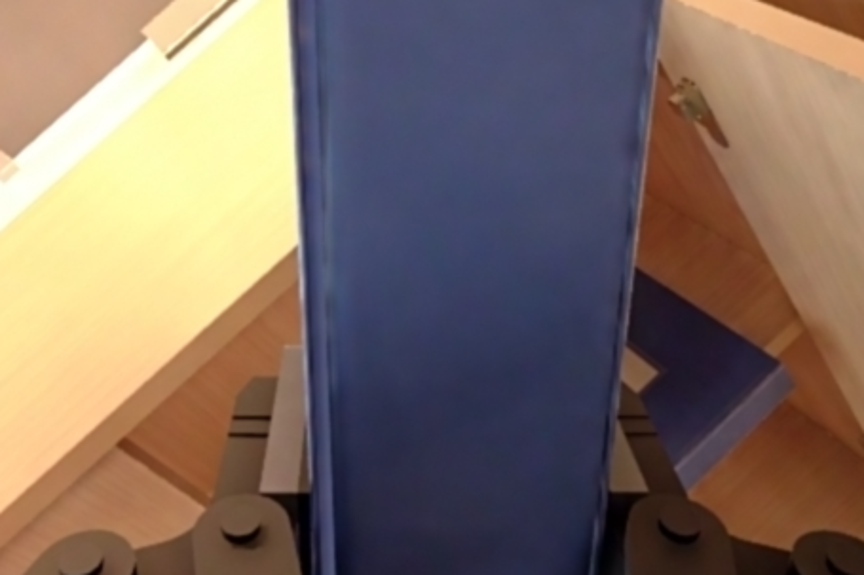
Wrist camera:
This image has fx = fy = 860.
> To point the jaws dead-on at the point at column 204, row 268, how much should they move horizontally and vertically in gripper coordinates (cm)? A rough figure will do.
12 cm left, 17 cm down
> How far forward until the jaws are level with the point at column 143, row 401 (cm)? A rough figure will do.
29 cm
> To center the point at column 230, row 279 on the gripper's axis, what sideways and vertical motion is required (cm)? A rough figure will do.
9 cm left, 17 cm down
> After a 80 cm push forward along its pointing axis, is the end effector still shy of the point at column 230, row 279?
no
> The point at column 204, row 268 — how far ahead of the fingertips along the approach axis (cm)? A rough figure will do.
37 cm
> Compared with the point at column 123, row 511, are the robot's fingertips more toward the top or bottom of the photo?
top
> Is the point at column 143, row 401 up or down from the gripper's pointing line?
down
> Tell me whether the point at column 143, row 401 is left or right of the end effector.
left
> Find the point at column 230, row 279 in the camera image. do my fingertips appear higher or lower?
lower
